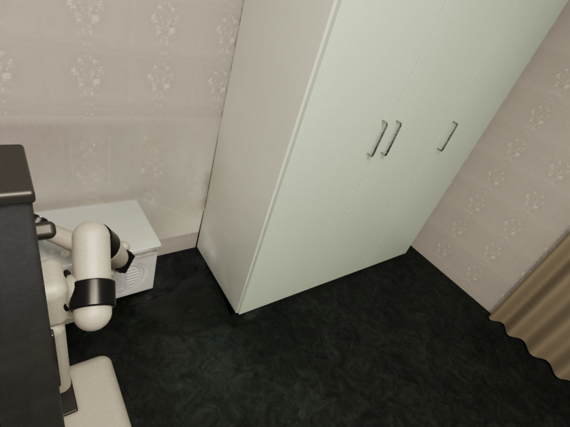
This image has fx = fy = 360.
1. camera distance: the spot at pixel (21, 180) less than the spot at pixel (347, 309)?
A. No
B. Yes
B.
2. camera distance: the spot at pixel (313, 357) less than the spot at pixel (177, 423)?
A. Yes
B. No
B.
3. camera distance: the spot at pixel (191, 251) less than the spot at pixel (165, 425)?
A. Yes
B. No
B.
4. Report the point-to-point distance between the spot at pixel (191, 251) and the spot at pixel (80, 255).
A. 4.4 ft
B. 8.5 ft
A.
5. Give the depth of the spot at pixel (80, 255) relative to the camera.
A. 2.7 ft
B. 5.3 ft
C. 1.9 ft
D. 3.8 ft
A.
